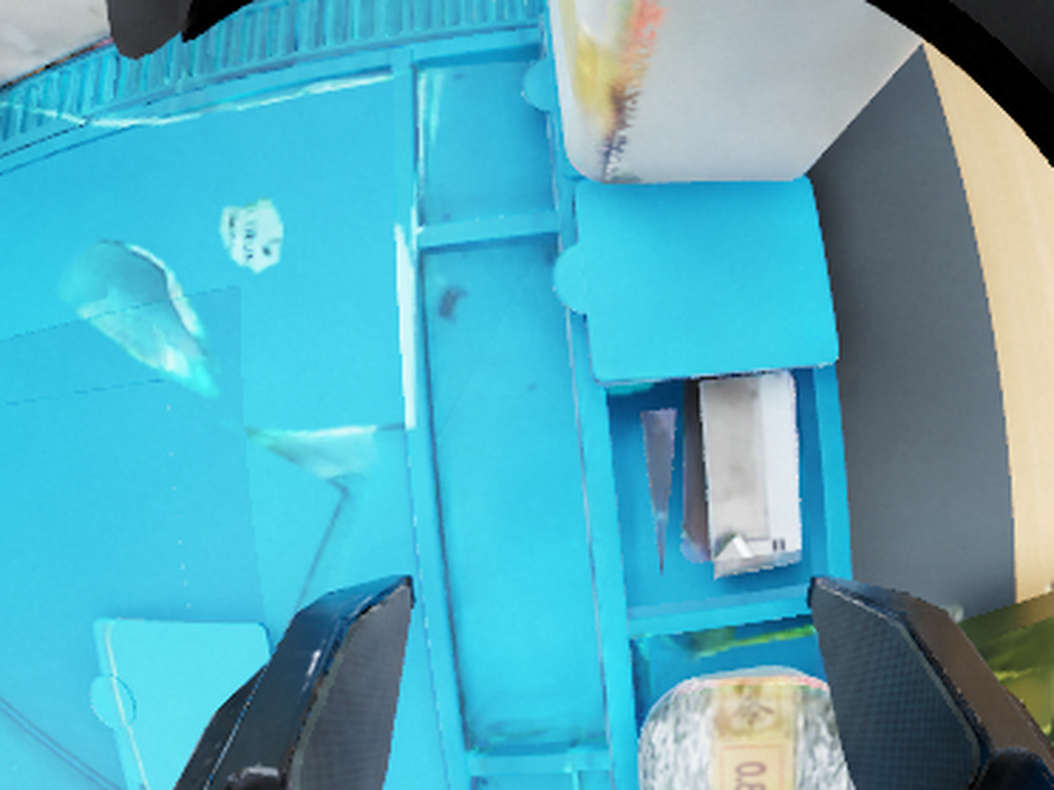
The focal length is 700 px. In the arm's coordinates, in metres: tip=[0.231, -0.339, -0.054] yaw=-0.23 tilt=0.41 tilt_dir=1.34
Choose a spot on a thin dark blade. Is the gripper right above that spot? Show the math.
Thin dark blade: at (664, 428)
Going straight down, the gripper lands at: (607, 571)
Error right in the picture ≈ 0.011 m
Error up in the picture ≈ 0.027 m
Picture right, in the arm's axes = (cos(yaw), sin(yaw)) = (cos(-0.23), sin(-0.23)) = (0.974, -0.228)
Picture up, in the arm's axes = (-sin(yaw), cos(yaw)) = (0.228, 0.974)
Move = error right × picture right + error up × picture up = 0.011 × (0.974, -0.228) + 0.027 × (0.228, 0.974) = (0.017, 0.024) m
Goal = tip + move = (0.231, -0.339) + (0.017, 0.024) = (0.248, -0.315) m
Length of the move = √(0.017² + 0.024²) = 0.029 m
Lined up (within 0.02 m)? 0.029 ≥ 0.02, so no
